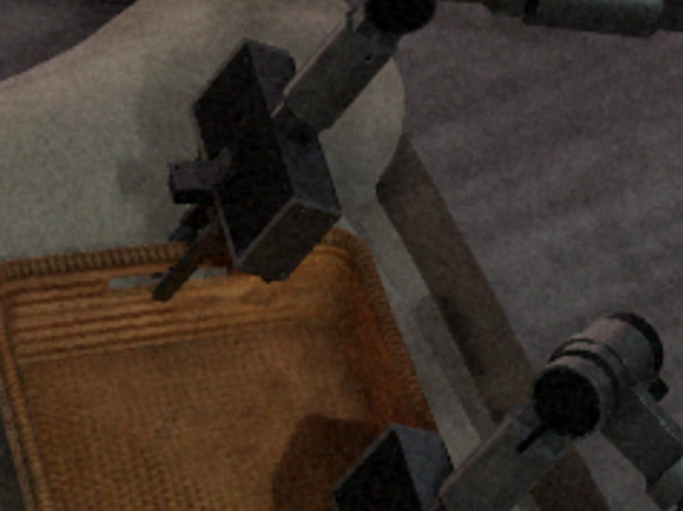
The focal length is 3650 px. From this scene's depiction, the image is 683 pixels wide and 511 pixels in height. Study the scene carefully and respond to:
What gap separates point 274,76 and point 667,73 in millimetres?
992

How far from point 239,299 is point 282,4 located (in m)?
0.58

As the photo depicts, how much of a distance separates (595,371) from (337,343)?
507 mm

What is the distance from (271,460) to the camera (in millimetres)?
2675

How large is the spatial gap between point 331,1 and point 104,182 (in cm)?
48.9

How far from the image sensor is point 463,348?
3026mm

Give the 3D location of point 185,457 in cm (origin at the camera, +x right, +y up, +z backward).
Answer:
(-11.4, -14.8, -267.1)

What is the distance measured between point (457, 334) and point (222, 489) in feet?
1.43

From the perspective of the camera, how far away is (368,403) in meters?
2.70

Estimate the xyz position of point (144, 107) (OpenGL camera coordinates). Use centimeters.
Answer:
(-15.8, 11.9, -294.5)

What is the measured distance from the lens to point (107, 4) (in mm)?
3603

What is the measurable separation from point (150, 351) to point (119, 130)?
0.832 feet

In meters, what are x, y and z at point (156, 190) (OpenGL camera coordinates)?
(-0.145, 0.051, -2.871)

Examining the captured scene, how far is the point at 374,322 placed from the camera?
8.788ft

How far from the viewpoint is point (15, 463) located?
8.714 ft

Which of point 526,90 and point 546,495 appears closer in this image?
point 546,495

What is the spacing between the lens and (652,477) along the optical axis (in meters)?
2.31

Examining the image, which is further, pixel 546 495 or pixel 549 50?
pixel 549 50

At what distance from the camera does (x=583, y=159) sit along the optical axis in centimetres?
348.7

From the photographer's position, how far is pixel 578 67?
355.9 cm
